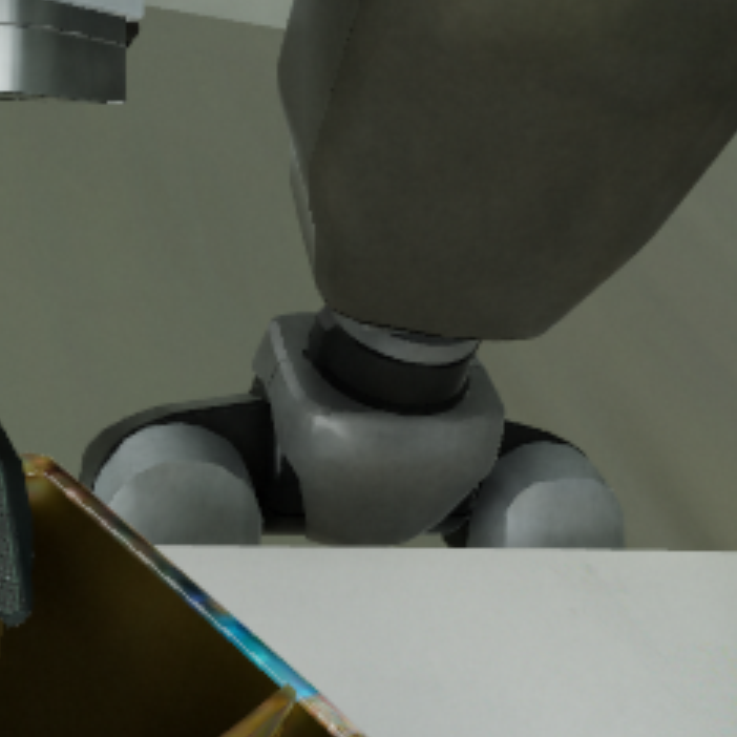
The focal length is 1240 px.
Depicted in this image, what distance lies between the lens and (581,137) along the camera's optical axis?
20.81 inches

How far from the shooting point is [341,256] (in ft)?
1.90

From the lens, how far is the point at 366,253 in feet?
1.88

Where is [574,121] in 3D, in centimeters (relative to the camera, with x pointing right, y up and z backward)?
(8.5, 10.1, -52.1)

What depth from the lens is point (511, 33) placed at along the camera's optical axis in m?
0.48

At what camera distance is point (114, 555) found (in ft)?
1.05

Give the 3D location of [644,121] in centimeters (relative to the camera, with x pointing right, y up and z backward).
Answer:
(11.5, 10.3, -52.9)

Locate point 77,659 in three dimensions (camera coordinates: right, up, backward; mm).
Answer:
(-83, -82, -345)

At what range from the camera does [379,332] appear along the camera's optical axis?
64.0 centimetres

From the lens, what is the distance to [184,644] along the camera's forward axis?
31.2 cm

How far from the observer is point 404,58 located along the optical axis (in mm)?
500

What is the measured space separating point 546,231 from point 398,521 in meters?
0.21

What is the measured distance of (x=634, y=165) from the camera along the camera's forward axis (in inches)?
21.71
